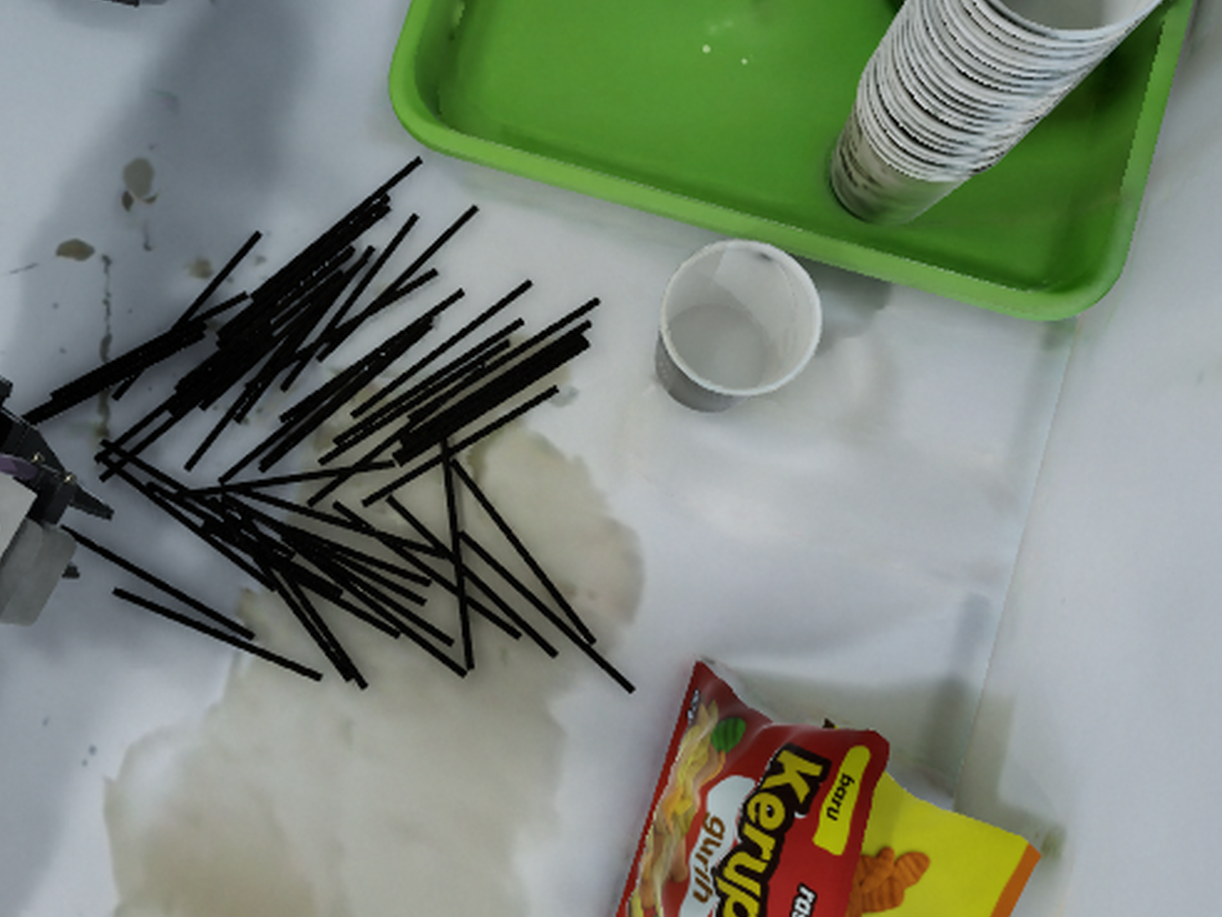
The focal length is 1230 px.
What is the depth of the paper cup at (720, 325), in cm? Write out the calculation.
True size ≈ 8.2 cm
Edge pixels: (655, 353), (814, 287)
Size in the image = √((814 - 655)² + (353 - 287)²) = 172 px
Distance = focal length × true size / size in the image = 1230 × 8.2 / 172 = 58.6 cm
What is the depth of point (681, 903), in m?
0.518
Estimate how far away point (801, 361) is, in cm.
53.5
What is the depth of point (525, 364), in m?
0.626
